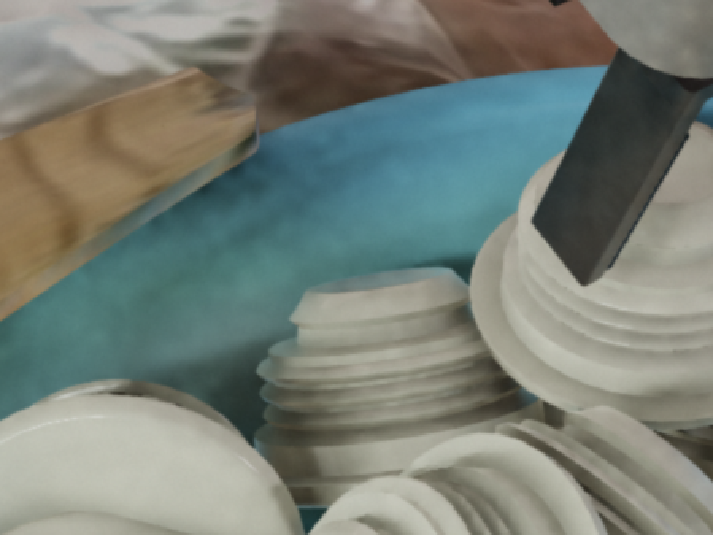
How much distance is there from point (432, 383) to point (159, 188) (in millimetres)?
83

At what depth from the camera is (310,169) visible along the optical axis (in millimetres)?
632

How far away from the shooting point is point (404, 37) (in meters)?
0.77

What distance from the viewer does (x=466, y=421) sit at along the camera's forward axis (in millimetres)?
592

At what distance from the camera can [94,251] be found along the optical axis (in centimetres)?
55.0

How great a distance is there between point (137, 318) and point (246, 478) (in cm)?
8.0

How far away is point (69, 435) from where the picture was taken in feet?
1.83

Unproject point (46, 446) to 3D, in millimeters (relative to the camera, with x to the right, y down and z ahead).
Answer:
(-67, 39, 558)

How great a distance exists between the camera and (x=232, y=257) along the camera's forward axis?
0.64 m

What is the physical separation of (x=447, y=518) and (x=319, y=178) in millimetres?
156

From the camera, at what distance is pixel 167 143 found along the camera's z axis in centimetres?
60.8

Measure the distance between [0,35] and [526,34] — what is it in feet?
0.56

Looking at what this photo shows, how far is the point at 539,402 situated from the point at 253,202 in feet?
0.28

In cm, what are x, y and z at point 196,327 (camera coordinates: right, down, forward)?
(-4.0, 1.5, 64.0)

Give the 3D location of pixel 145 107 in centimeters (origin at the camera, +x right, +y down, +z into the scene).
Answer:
(-5.7, -4.4, 69.3)

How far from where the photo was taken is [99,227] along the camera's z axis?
1.810ft

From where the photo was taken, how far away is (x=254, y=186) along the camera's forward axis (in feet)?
2.06
